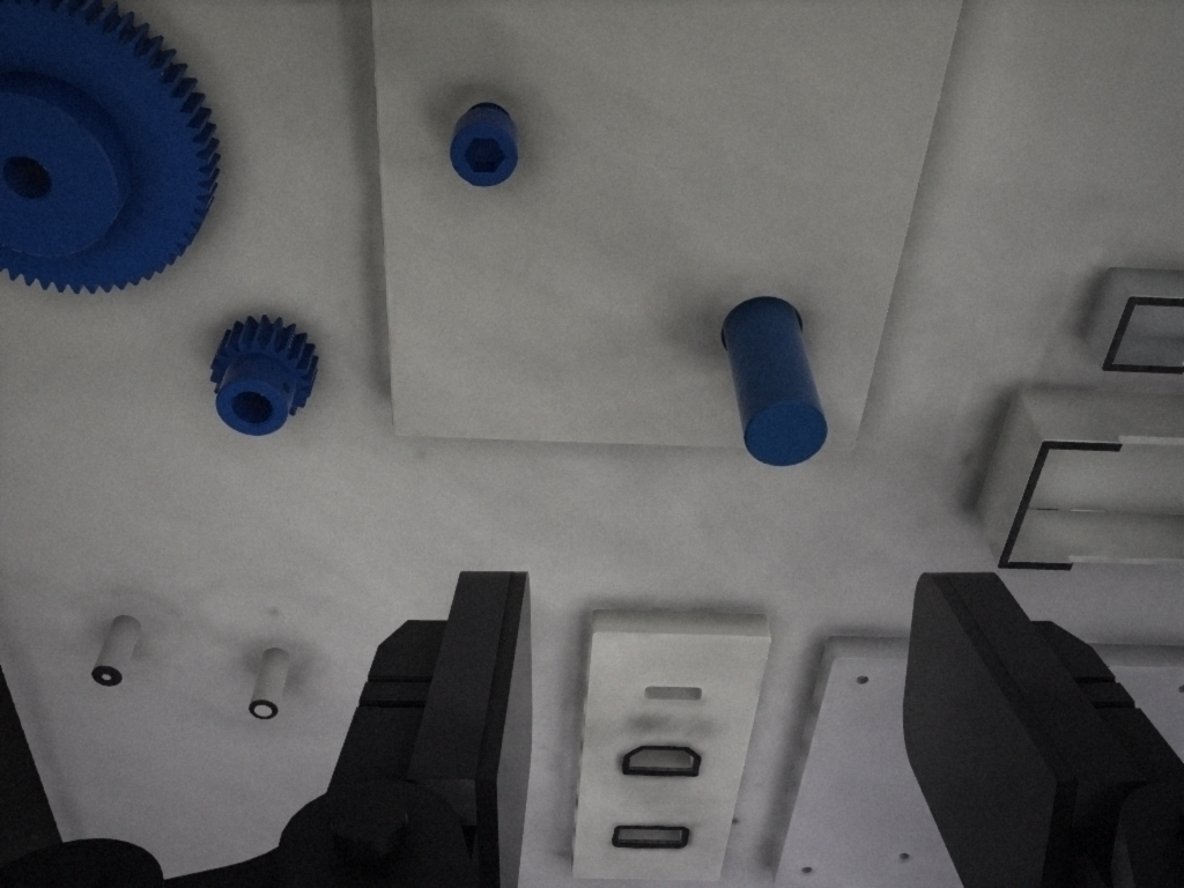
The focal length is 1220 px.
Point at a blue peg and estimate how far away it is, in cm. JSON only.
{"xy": [774, 436], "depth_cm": 22.7}
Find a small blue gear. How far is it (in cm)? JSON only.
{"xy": [274, 384], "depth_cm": 25.5}
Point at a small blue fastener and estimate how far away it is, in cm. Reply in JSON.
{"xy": [476, 160], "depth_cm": 22.2}
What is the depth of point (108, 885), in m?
0.077
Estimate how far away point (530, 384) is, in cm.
26.3
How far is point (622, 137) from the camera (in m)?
0.228
